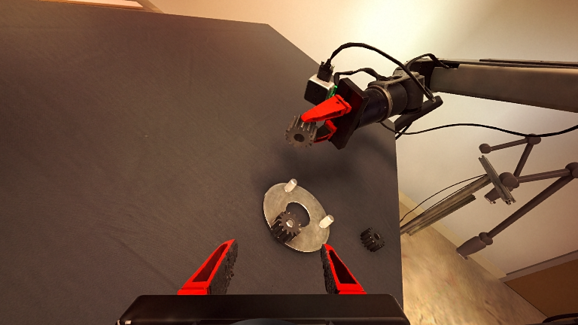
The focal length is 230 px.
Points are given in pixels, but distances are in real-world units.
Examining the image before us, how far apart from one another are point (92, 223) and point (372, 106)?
0.39 m

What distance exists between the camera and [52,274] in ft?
0.68

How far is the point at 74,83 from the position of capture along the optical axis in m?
0.35

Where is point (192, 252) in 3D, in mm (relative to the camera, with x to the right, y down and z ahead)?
(-120, 111, 280)

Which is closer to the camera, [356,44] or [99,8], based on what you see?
[356,44]

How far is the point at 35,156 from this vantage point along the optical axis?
0.858 ft

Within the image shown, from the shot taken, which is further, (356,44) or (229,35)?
(229,35)

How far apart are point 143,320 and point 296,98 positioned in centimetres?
74.0

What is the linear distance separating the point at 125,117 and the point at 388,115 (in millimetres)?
425

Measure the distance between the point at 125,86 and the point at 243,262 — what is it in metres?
0.37

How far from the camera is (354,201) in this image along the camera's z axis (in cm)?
54.2

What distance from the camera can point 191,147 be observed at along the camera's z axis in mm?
391

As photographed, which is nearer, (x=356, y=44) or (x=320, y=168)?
(x=356, y=44)

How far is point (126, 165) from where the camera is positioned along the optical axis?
1.016ft

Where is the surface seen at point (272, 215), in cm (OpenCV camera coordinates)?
(-2.8, 8.7, 37.3)

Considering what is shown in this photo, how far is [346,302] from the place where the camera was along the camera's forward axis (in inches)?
3.54

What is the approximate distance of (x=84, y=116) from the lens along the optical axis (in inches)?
12.82
